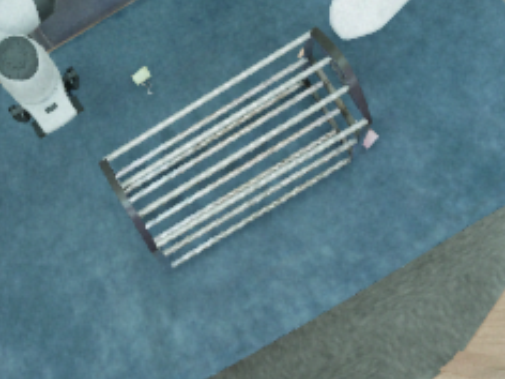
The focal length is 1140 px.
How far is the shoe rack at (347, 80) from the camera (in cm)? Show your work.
Real span ≈ 42.2 cm
Edges: (130, 220), (357, 80)
Span in pixels = √((357 - 130)² + (220 - 80)²) = 267 px
Distance = focal length · real span / span in pixels = 1140 · 42.2 / 267 = 180.2 cm
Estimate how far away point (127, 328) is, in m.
2.220
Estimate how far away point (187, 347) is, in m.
2.204
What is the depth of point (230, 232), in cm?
218.5
